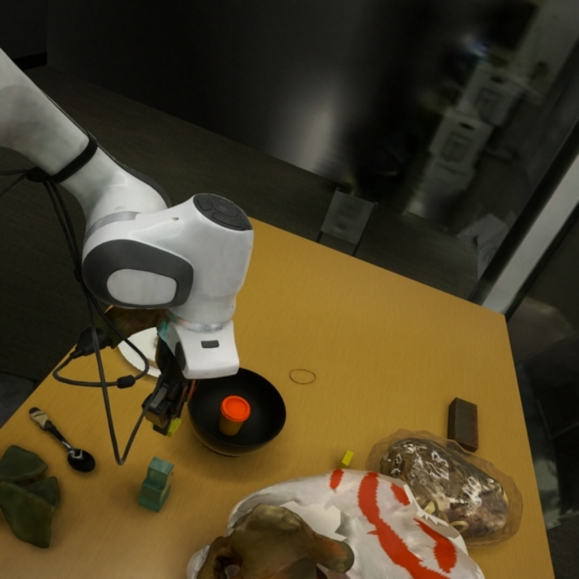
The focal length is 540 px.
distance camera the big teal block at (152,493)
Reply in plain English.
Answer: 0.77 m or so.
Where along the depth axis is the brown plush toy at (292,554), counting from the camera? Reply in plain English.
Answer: 0.68 m, roughly.
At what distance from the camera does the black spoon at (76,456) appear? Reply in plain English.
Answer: Depth: 0.83 m.
